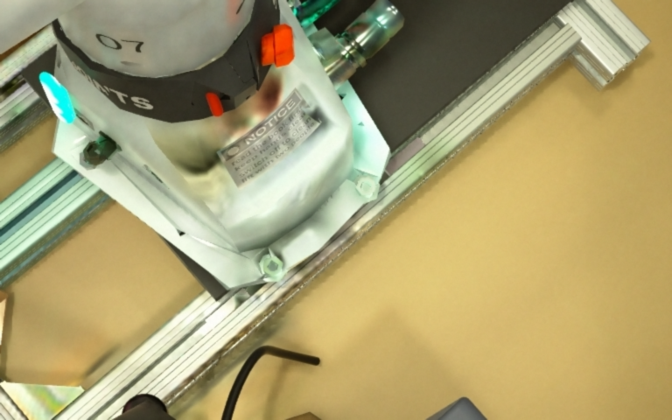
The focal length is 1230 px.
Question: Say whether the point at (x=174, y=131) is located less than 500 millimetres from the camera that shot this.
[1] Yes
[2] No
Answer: 2

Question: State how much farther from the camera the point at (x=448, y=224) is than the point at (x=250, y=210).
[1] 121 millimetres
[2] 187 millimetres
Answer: 1

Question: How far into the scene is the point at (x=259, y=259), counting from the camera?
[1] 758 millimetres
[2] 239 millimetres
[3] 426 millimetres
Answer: 1

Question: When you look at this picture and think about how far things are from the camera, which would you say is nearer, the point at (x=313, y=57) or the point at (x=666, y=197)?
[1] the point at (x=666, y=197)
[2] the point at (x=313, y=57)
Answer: 2

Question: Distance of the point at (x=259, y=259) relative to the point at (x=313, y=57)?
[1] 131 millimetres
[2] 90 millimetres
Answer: 1

